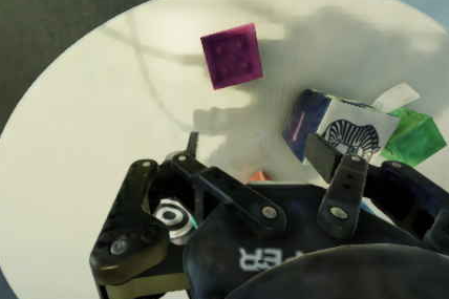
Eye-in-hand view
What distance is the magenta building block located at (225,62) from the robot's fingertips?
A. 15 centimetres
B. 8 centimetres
B. 8 centimetres

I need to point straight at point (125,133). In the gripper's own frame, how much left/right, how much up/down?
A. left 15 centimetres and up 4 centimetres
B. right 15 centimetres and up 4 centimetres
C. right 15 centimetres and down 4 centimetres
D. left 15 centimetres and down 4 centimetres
D. left 15 centimetres and down 4 centimetres

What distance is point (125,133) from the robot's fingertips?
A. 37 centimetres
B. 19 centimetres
B. 19 centimetres

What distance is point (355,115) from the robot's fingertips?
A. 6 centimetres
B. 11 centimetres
B. 11 centimetres

